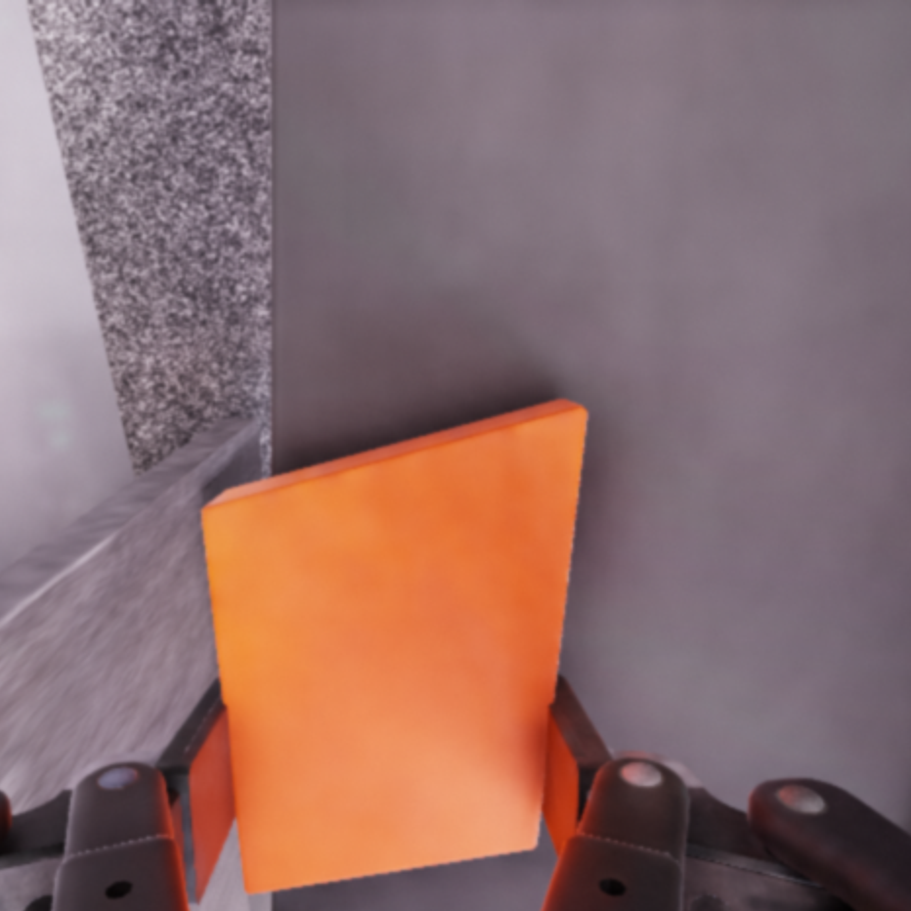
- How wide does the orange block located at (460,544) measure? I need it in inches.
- I'd say 2 inches.
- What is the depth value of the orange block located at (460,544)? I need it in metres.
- It's roughly 0.12 metres from the lens.
